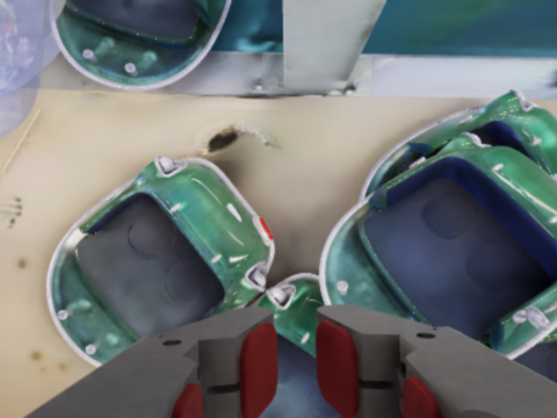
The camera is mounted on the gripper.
I want to know how far the surface at <197, 214> is from the camera. Roughly is fine. 13 inches
How far apart, point to point, are the grey metal post at <334, 41> and the surface at <382, 274>? Roughly is fine. 6 inches
If you measured straight from the surface at <197, 214> to the surface at <540, 48> with a ruler, what would you get? Roughly is fine. 13 inches
What's the front-to-back distance from the surface at <339, 337> to the grey metal post at <334, 41>, relative to the camera? Roughly is fine. 4 inches
Determine the additional camera distance of the surface at <312, 382> over the surface at <453, 300>. Roughly is fine. 3 inches
Please report the distance between the lens and the surface at <540, 48>. Roughly is fine. 15 inches
Pick the nearer of the surface at <263, 72> and the surface at <382, 274>. The surface at <382, 274>
